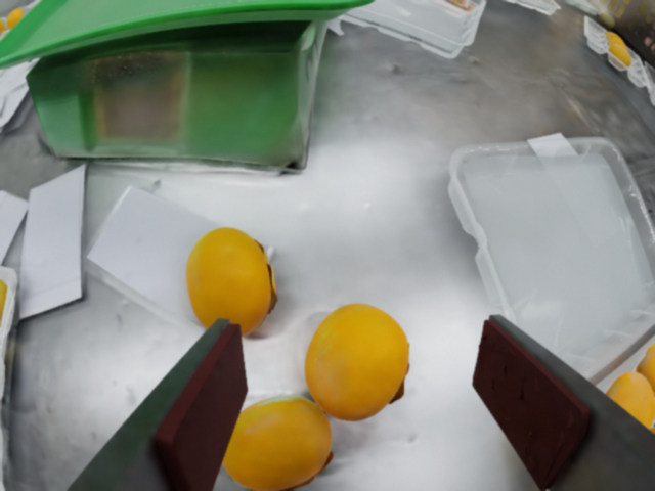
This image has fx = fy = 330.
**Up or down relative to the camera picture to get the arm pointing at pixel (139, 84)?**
up

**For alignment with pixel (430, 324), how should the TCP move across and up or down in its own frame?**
right 0.051 m; down 0.035 m

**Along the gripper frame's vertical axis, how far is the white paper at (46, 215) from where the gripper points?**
up 0.033 m

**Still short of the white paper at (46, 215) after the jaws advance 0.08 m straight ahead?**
yes

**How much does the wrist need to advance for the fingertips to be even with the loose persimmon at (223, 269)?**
about 0.058 m

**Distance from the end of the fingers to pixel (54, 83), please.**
about 0.270 m

